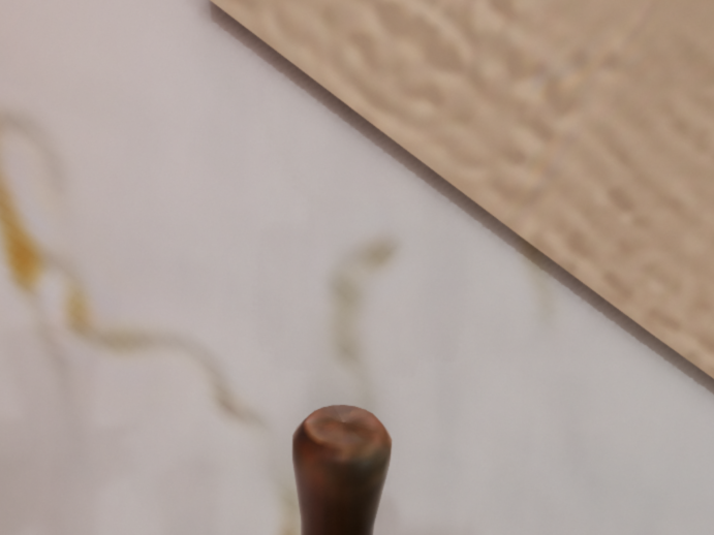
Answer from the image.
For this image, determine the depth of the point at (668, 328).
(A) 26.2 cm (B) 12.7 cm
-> B
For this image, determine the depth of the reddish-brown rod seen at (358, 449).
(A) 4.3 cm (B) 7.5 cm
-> B
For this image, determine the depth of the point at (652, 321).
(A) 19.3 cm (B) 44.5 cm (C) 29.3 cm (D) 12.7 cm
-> D
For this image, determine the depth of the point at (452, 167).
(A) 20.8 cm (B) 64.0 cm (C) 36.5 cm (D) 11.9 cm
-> D
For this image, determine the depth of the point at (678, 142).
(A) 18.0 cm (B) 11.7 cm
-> B
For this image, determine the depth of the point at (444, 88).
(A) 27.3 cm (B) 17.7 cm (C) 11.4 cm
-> C
